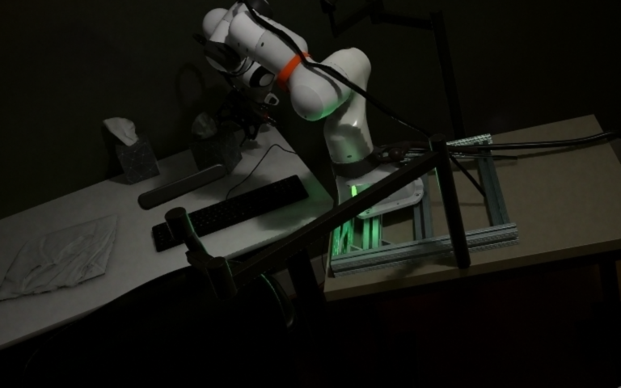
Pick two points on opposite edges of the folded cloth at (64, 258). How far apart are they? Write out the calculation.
Physical size ≈ 31.8 cm
Edge pixels: (5, 276), (113, 244)
Apparent size = √((113 − 5)² + (276 − 244)²) = 113 px
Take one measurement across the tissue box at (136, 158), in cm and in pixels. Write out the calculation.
Physical size ≈ 12.7 cm
Edge pixels: (132, 144), (144, 180)
Apparent size = √((144 − 132)² + (180 − 144)²) = 38 px
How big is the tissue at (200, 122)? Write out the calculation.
Physical size ≈ 7.7 cm
Edge pixels: (198, 114), (206, 138)
Apparent size = √((206 − 198)² + (138 − 114)²) = 25 px
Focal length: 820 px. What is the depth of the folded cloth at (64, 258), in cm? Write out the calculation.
Depth = focal length × physical size ÷ apparent size = 820 × 31.8 ÷ 113 = 230.8 cm
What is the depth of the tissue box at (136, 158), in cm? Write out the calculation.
Depth = focal length × physical size ÷ apparent size = 820 × 12.7 ÷ 38 = 274.1 cm
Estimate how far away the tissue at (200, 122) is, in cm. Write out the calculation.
Depth = focal length × physical size ÷ apparent size = 820 × 7.7 ÷ 25 = 252.6 cm
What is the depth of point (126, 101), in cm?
276.9
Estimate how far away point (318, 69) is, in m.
1.923
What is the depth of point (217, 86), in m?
2.837
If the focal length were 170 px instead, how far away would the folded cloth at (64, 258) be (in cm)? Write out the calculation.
Depth = focal length × physical size ÷ apparent size = 170 × 31.8 ÷ 113 = 47.8 cm
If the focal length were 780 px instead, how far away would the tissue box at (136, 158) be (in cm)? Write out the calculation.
Depth = focal length × physical size ÷ apparent size = 780 × 12.7 ÷ 38 = 260.7 cm
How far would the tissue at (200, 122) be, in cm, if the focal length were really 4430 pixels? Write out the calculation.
Depth = focal length × physical size ÷ apparent size = 4430 × 7.7 ÷ 25 = 1364.4 cm
